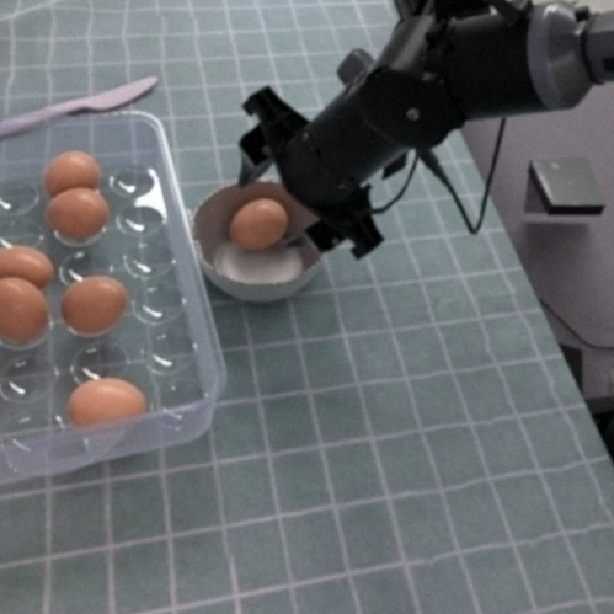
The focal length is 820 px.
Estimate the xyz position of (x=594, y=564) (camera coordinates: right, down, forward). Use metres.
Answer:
(0.203, 0.180, 0.579)

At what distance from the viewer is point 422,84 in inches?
17.13

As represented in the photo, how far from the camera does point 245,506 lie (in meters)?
0.588

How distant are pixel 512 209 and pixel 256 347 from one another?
0.457m

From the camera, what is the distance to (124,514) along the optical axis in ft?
1.902

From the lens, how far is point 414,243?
0.747 m

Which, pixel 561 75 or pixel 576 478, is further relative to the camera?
pixel 576 478

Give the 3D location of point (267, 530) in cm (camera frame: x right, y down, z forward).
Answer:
(-2.7, 15.4, 57.9)

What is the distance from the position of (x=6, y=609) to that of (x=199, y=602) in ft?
0.393

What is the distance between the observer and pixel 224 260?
71.6cm

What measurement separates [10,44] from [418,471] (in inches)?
24.72

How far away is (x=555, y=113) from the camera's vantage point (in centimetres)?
110.2

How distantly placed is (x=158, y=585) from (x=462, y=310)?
1.077 ft

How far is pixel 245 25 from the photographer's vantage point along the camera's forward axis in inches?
36.64

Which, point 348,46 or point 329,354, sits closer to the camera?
point 329,354

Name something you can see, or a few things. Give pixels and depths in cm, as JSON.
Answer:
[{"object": "brown egg", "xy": [261, 231], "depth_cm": 69.9}]

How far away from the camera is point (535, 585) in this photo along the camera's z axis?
0.568 m

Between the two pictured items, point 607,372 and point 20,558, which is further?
point 607,372
